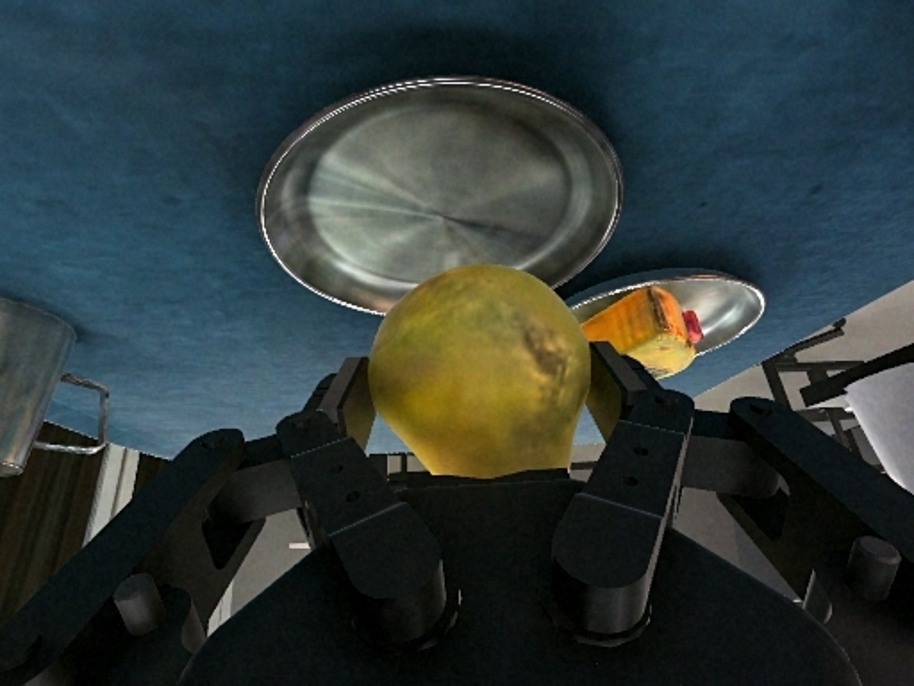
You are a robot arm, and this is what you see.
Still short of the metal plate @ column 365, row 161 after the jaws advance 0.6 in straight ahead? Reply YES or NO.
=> YES
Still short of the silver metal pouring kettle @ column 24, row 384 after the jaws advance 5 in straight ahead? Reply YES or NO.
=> NO
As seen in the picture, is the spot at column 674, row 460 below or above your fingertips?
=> below
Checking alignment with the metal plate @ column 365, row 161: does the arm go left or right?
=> left
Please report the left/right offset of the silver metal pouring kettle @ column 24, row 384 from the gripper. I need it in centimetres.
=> 21.6 to the left
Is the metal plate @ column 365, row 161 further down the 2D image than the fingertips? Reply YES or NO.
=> NO
